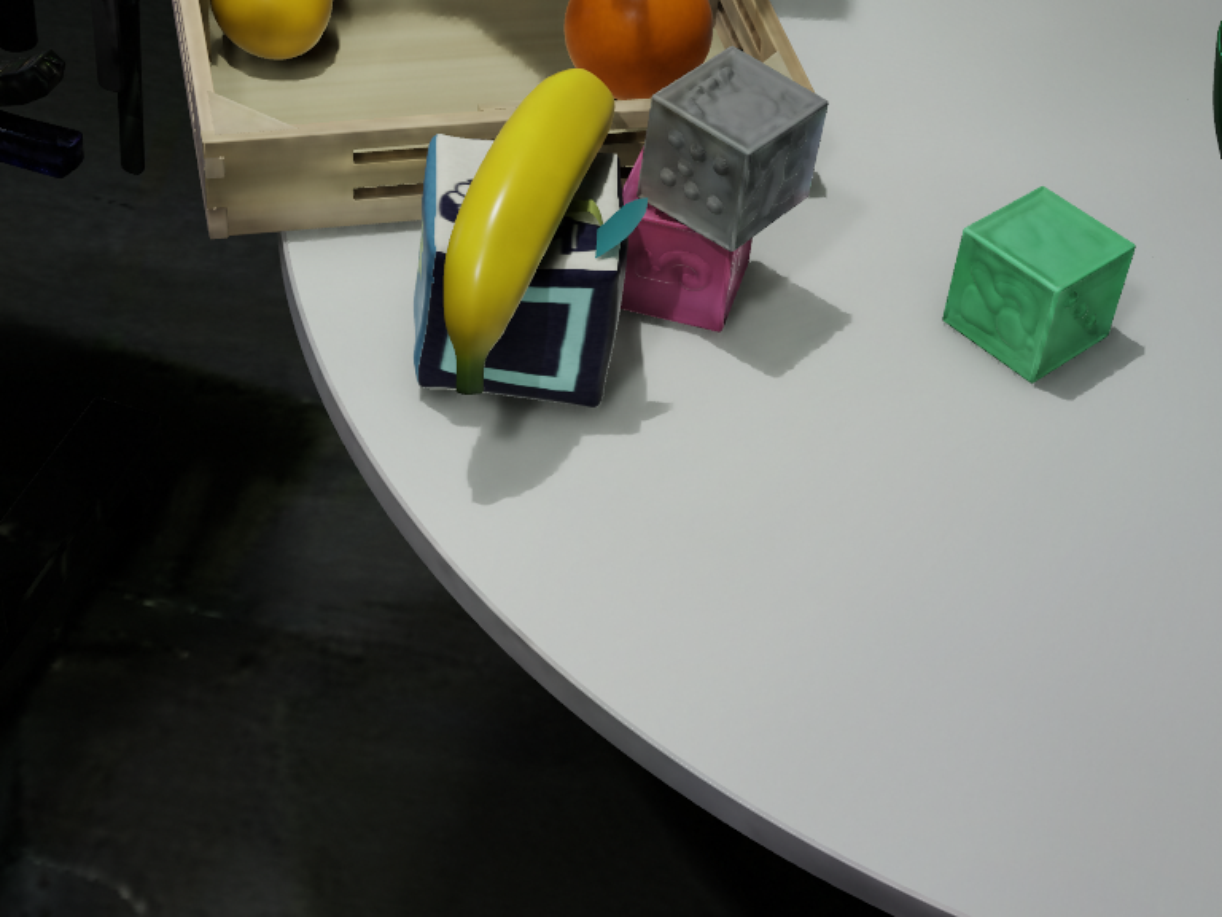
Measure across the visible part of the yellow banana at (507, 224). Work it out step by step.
Physical span ≈ 3.8 cm
Opposite edges: (461, 202), (548, 244)
Span in the image = √((548 − 461)² + (244 − 202)²) = 97 px
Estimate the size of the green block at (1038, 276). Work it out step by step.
Physical span ≈ 7.5 cm
Opposite edges: (989, 354), (1081, 210)
Span in the image = √((1081 − 989)² + (354 − 210)²) = 171 px
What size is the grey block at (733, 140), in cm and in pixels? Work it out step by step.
Physical span ≈ 7.6 cm
Opposite edges: (684, 225), (774, 70)
Span in the image = √((774 − 684)² + (225 − 70)²) = 179 px
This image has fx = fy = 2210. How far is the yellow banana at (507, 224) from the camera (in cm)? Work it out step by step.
Depth = focal length × physical span ÷ span in the image = 2210 × 3.8 ÷ 97 = 86.6 cm
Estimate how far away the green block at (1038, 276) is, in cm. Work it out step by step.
Depth = focal length × physical span ÷ span in the image = 2210 × 7.5 ÷ 171 = 96.9 cm
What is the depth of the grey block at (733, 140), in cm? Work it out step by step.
Depth = focal length × physical span ÷ span in the image = 2210 × 7.6 ÷ 179 = 93.8 cm
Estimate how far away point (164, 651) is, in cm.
178.0
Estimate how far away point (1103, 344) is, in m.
0.994
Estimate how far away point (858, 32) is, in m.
1.162
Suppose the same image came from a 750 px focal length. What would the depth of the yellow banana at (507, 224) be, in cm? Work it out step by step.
Depth = focal length × physical span ÷ span in the image = 750 × 3.8 ÷ 97 = 29.4 cm
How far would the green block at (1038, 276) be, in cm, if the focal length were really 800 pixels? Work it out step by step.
Depth = focal length × physical span ÷ span in the image = 800 × 7.5 ÷ 171 = 35.1 cm
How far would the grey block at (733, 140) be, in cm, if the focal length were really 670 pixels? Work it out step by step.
Depth = focal length × physical span ÷ span in the image = 670 × 7.6 ÷ 179 = 28.4 cm
